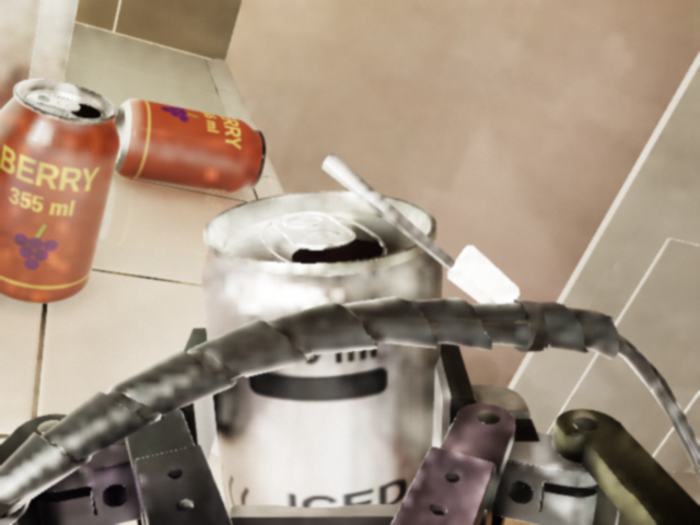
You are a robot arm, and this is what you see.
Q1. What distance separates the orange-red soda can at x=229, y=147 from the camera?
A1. 63.3 centimeters

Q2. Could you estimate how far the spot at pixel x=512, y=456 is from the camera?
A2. 14.9 centimeters

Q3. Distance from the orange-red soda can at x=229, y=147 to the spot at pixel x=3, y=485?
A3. 54.1 centimeters

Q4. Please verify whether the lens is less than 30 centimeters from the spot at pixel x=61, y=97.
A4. Nope

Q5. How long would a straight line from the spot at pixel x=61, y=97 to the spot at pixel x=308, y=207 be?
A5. 28.6 centimeters

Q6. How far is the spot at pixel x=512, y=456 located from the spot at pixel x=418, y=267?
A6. 4.4 centimeters

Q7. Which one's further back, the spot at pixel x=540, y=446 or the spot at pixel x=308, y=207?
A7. The spot at pixel x=308, y=207

